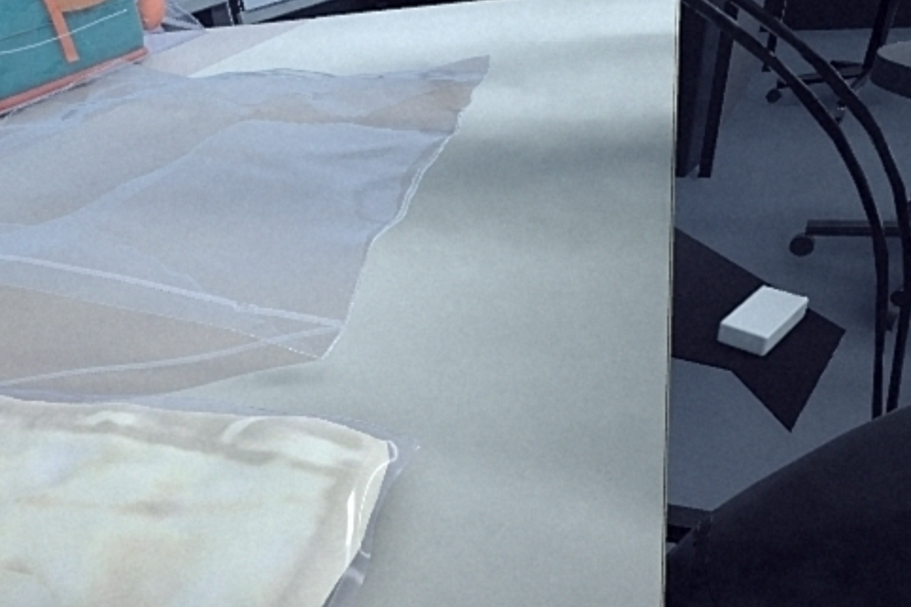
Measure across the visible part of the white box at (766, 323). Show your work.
Physical span ≈ 11.3 cm
Edges: (744, 301), (781, 338)
Apparent span = sqrt((781 - 744)^2 + (338 - 301)^2) = 52 px
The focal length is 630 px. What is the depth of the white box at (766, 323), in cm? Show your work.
Depth = focal length * physical span / apparent span = 630 * 11.3 / 52 = 136.9 cm
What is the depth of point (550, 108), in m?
0.337
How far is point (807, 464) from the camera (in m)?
0.325
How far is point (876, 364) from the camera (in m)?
0.345
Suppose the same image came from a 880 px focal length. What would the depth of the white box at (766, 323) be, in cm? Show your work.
Depth = focal length * physical span / apparent span = 880 * 11.3 / 52 = 191.2 cm
